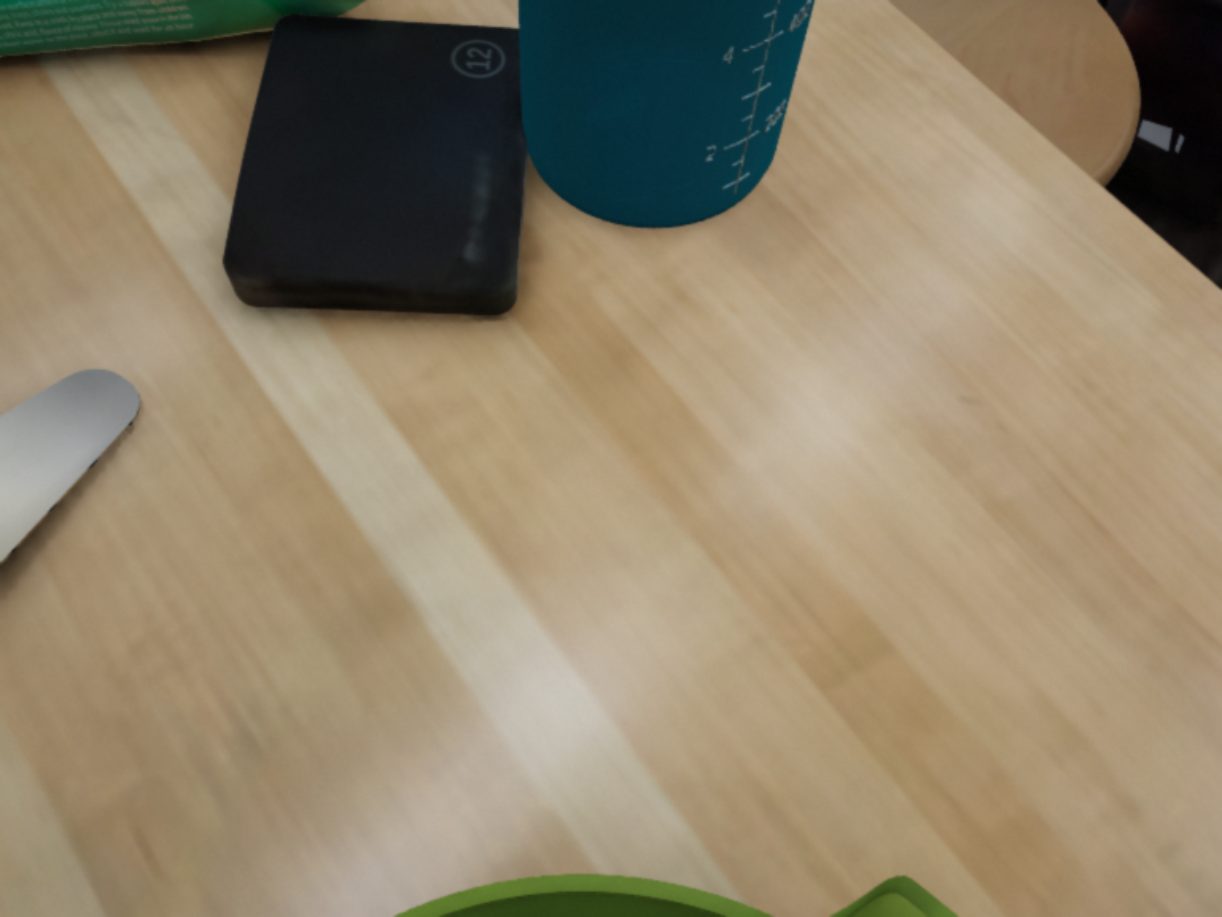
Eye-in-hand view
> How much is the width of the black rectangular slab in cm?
Around 9.4 cm
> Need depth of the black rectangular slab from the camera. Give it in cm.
Around 37.6 cm
